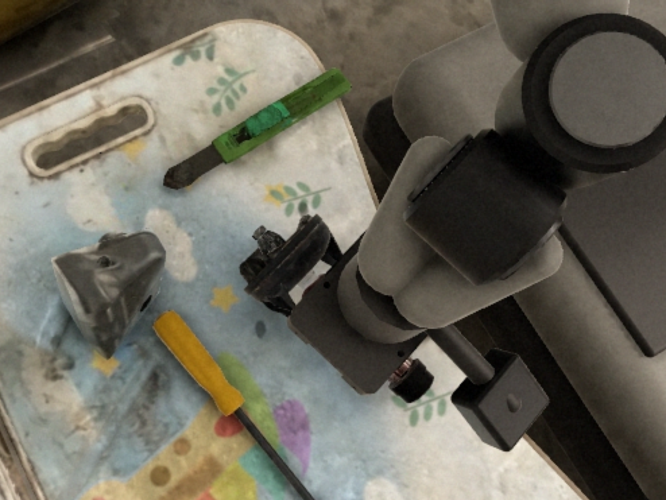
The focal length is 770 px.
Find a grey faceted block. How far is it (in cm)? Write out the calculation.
Pixel: (115, 268)
Edge pixels: (70, 312), (162, 271)
Size in the image = sqrt((162 - 70)^2 + (312 - 271)^2) = 101 px
Actual size ≈ 7.2 cm
Distance = focal length * actual size / size in the image = 770 * 7.2 / 101 = 54.9 cm
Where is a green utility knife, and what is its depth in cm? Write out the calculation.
Pixel: (239, 140)
Edge pixels: (164, 185), (344, 76)
Size in the image = sqrt((344 - 164)^2 + (185 - 76)^2) = 210 px
Actual size ≈ 17.3 cm
Distance = focal length * actual size / size in the image = 770 * 17.3 / 210 = 63.4 cm
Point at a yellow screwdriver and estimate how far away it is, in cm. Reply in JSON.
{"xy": [175, 336], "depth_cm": 53.7}
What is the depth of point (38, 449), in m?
0.530
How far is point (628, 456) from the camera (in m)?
0.638
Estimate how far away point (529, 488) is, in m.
0.538
